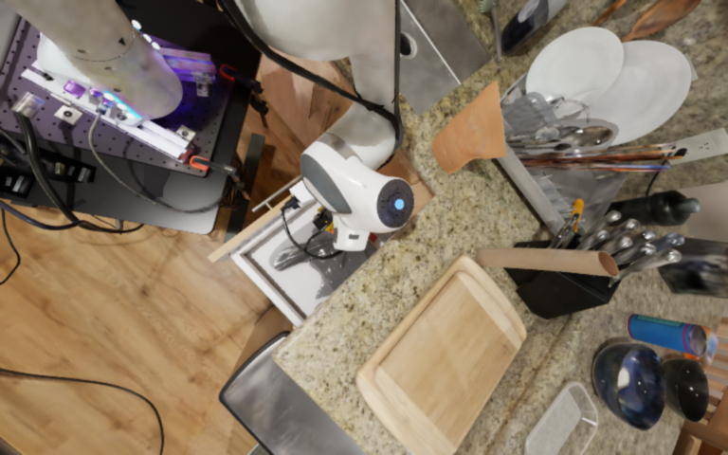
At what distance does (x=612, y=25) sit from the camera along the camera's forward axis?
624mm

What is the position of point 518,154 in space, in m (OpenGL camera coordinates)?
(0.420, 0.196, -0.626)

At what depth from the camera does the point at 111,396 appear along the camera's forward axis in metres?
1.032

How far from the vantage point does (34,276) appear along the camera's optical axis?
0.995 m

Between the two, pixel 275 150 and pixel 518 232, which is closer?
pixel 518 232

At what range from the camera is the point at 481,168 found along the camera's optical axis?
0.689 meters

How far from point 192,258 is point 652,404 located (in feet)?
5.600

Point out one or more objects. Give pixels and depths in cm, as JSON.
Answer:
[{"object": "large wooden cutting board", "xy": [371, 392], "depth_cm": 51.3}, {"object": "silver utensil", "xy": [644, 248], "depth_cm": 40.5}, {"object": "drawer", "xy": [245, 248], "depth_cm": 54.7}, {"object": "spoon", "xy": [552, 133], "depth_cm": 53.7}, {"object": "large plate", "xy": [570, 57], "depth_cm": 61.1}]

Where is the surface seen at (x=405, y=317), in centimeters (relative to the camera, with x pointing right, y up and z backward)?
(10.1, -21.9, -56.5)

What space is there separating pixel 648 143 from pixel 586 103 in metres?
0.379

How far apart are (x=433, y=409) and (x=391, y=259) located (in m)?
0.358

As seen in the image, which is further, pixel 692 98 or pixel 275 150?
pixel 275 150

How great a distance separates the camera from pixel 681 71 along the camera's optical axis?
52.0cm

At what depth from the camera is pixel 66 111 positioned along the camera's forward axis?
0.490 m

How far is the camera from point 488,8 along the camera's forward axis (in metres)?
0.720

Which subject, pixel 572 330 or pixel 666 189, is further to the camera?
pixel 666 189

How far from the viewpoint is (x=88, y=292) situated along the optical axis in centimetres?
104.2

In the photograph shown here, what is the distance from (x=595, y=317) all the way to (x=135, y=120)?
119.0 centimetres
